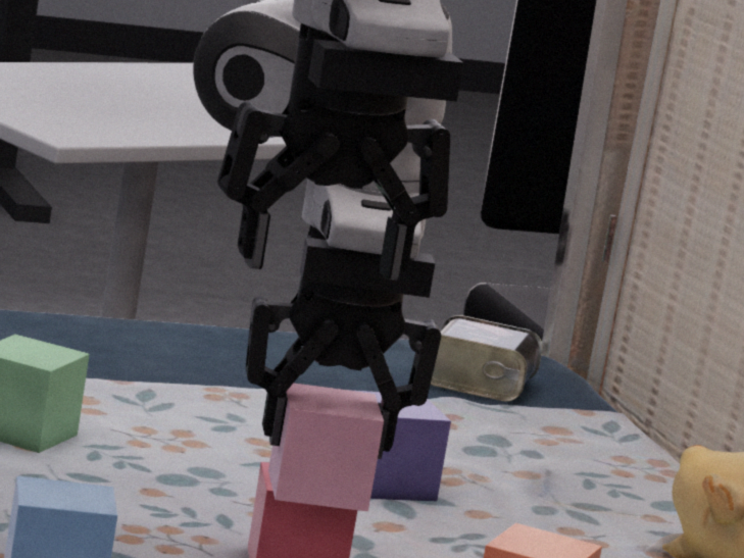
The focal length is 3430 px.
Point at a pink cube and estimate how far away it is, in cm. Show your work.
Location: (346, 459)
Edge pixels: (280, 440), (378, 453)
Apparent size = sqrt((378 - 280)**2 + (453 - 440)**2) = 99 px
Real size ~ 7.1 cm
Depth = focal length * real size / apparent size = 3430 * 7.1 / 99 = 246.0 cm
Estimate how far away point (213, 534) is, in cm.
266.1
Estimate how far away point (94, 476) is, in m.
2.745
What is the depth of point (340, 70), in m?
2.103
